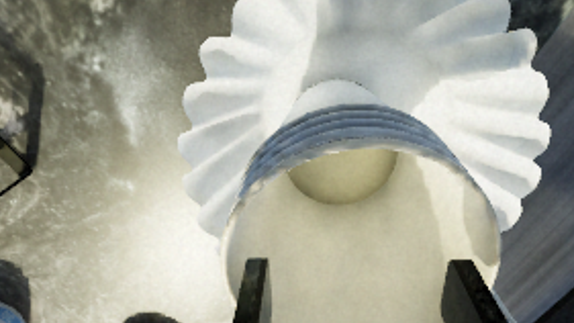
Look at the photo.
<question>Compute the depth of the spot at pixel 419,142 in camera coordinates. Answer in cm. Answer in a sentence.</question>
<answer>The spot at pixel 419,142 sits 12.6 centimeters from the camera.</answer>
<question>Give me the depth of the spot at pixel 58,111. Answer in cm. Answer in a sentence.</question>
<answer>The z-distance from the camera to the spot at pixel 58,111 is 27.7 centimeters.</answer>
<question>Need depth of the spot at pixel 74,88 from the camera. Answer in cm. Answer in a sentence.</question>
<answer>The camera's distance to the spot at pixel 74,88 comes out to 27.1 centimeters.</answer>
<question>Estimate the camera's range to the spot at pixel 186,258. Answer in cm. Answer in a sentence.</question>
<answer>In this image, the depth of the spot at pixel 186,258 is roughly 31.2 centimeters.</answer>
